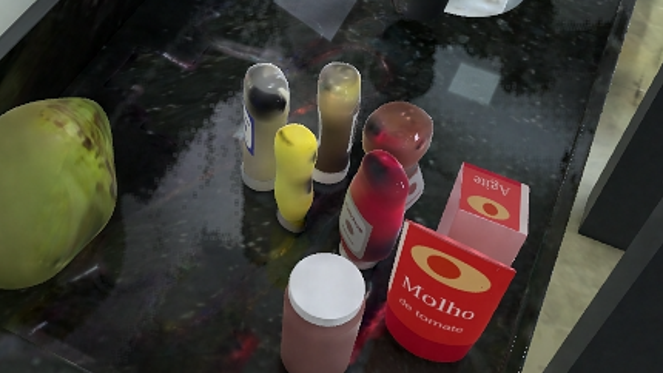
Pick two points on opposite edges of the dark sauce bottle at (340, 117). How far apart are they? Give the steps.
Actual span ~ 4.1 cm
Edge pixels: (317, 116), (357, 118)
Span in the image = sqrt((357 - 317)**2 + (118 - 116)**2) = 40 px
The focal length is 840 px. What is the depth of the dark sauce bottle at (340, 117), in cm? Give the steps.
Depth = focal length * actual span / span in the image = 840 * 4.1 / 40 = 86.1 cm
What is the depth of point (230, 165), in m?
0.97
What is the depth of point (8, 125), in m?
0.82
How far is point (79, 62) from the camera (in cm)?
105.4
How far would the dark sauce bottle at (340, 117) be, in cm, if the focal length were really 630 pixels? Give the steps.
Depth = focal length * actual span / span in the image = 630 * 4.1 / 40 = 64.6 cm
